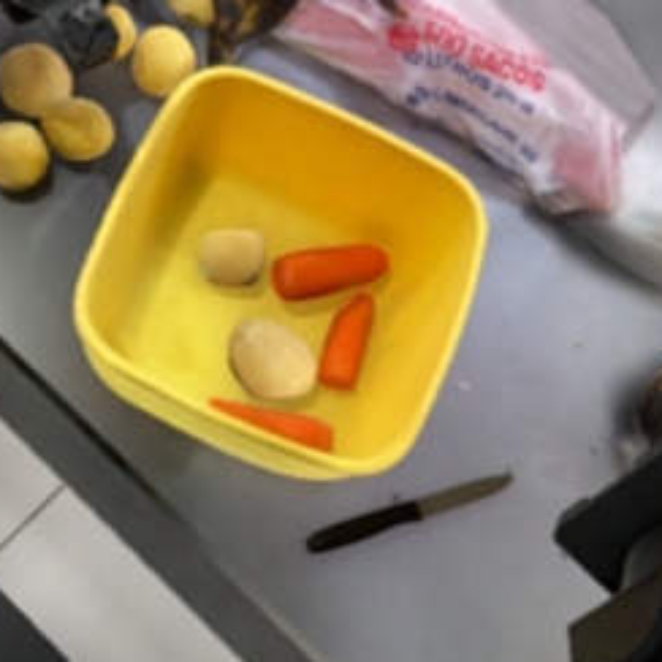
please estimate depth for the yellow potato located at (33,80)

The camera is 631 mm from the yellow potato located at (33,80).

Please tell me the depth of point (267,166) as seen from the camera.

Around 667 mm.

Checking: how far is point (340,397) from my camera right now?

661 mm, roughly.

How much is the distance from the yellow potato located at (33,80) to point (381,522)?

It's about 355 mm.

